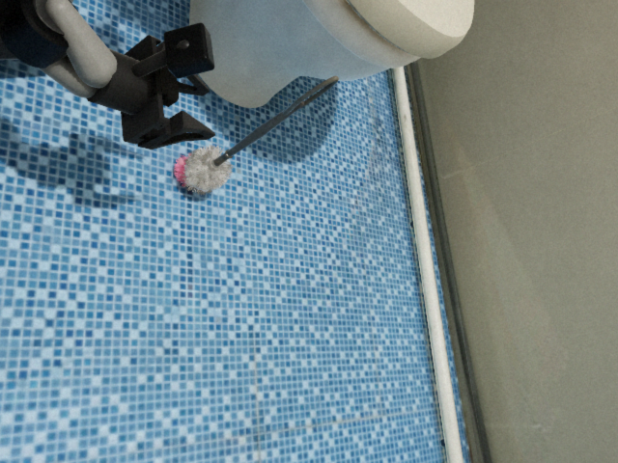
Query: Estimate the distance from the camera to point <482, 403>.
a. 439 mm
b. 267 mm
c. 723 mm
d. 1190 mm
Result: d
Query: Distance of point <597, 312> from the lens?
a. 504 mm
b. 2101 mm
c. 1029 mm
d. 247 mm
Result: c
Query: Is point <603, 57> less than 680 mm out from the lens?
a. Yes
b. No
Result: b
